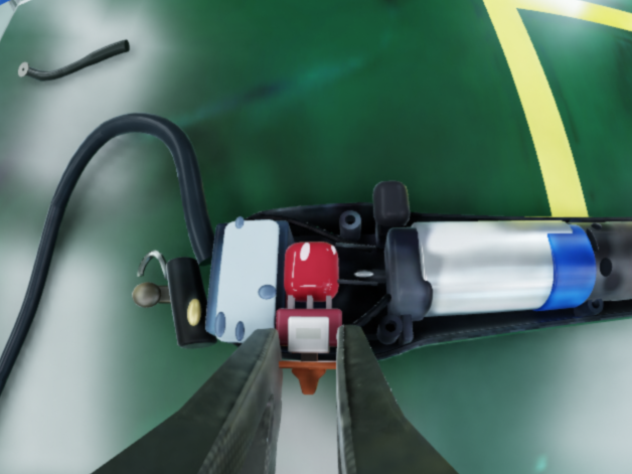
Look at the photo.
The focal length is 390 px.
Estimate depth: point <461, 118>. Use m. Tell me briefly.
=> Somewhere near 0.150m.
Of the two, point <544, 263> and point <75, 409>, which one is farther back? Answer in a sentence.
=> Point <75, 409> is the more distant one.
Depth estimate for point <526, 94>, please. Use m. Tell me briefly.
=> Depth: 0.152m.
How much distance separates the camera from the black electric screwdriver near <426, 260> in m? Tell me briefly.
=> 0.095m.
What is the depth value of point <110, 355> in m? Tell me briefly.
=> Depth: 0.135m.
